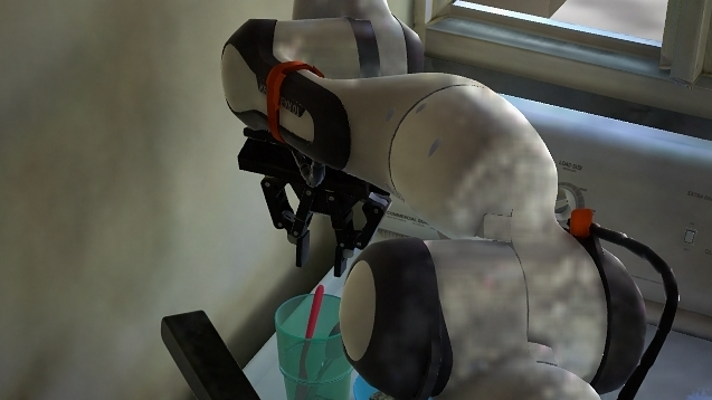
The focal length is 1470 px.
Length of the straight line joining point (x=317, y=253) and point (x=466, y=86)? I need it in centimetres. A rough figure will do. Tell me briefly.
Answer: 93 centimeters
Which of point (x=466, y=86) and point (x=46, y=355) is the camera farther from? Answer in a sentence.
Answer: I think point (x=46, y=355).
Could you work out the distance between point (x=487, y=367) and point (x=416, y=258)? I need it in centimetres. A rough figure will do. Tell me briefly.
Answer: Approximately 9 centimeters.
